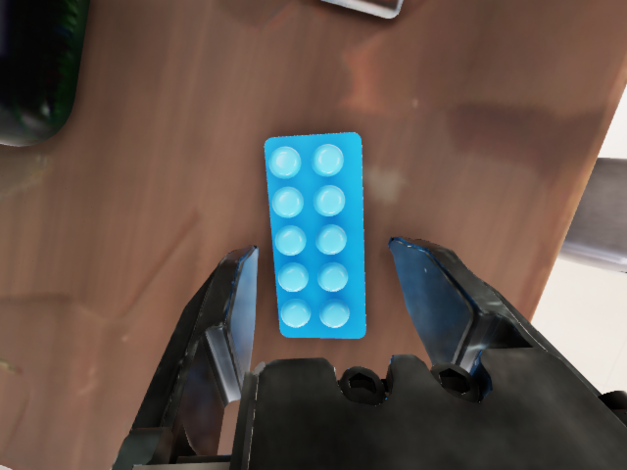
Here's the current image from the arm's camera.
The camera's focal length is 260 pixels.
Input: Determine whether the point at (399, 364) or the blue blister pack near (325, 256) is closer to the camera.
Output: the point at (399, 364)
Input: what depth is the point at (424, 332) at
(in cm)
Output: 8.4 centimetres
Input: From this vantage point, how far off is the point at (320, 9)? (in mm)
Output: 109 millimetres
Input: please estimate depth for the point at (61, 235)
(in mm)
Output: 111 millimetres
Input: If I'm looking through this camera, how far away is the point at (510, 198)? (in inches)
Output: 4.9 inches
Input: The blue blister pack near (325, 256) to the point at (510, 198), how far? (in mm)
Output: 86 millimetres
